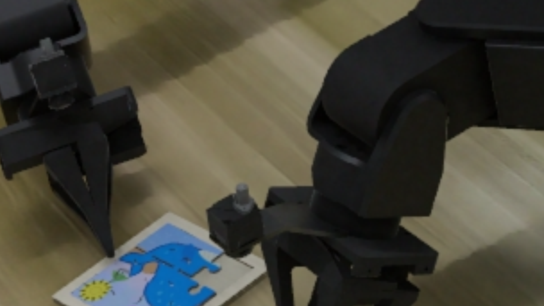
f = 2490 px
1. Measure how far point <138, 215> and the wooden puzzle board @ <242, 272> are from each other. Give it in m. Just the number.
0.12
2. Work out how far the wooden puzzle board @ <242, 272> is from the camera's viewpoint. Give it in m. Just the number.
1.67
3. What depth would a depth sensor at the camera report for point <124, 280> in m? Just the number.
1.68
